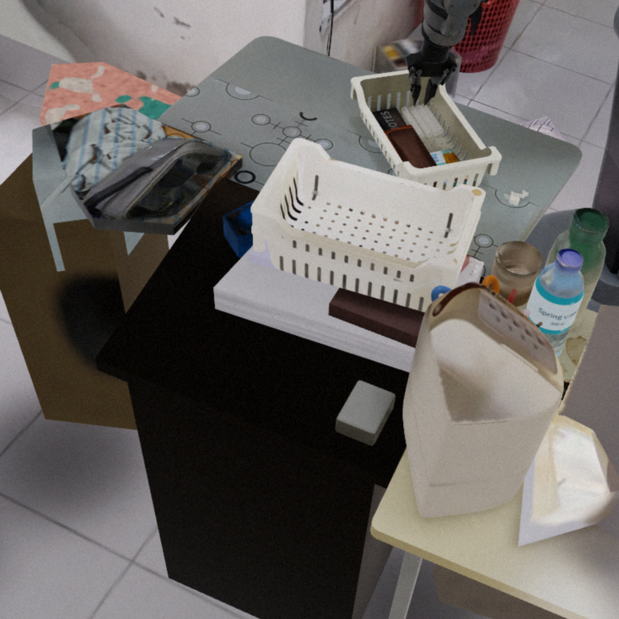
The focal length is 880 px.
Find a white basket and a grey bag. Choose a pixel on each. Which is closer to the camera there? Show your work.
White basket: at (359, 202), depth: about 135.7 cm
Grey bag: at (147, 178), depth: about 152.8 cm
Comparison: 135.7 < 152.8
Answer: white basket
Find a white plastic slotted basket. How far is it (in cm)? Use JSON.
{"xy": [461, 129], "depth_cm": 168.4}
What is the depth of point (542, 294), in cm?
125.9
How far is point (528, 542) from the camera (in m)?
1.16
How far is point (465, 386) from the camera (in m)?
1.03
